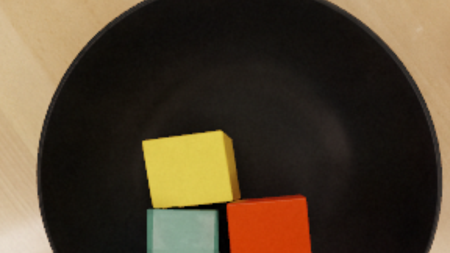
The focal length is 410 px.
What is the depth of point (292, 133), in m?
0.213
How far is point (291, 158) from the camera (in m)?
0.212
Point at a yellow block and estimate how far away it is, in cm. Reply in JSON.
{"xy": [211, 167], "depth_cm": 18.1}
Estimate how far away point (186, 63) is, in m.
0.204
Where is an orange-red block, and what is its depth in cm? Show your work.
Position in the image: (260, 231)
Opposite edges: (228, 232), (309, 225)
Apparent span = sqrt((309 - 228)**2 + (232 - 225)**2) = 81 px
Actual span ~ 3.6 cm
Depth = focal length * actual span / apparent span = 410 * 3.6 / 81 = 18.2 cm
